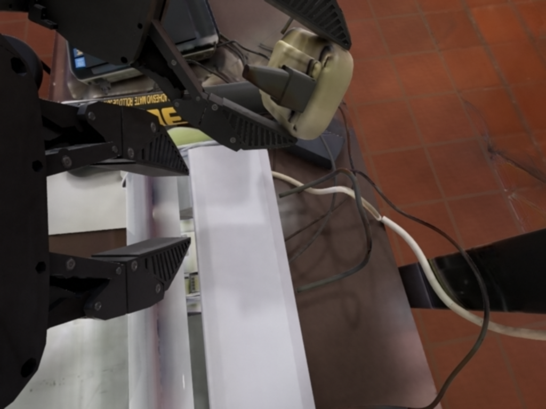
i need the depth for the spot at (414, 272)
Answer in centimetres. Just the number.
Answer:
45.9
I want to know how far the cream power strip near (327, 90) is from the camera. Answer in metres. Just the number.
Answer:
0.202
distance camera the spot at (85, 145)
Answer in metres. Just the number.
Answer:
0.112
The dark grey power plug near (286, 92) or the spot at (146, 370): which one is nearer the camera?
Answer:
dark grey power plug near (286, 92)
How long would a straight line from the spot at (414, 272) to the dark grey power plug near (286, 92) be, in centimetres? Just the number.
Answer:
39.0
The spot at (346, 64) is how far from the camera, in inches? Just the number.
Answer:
7.9
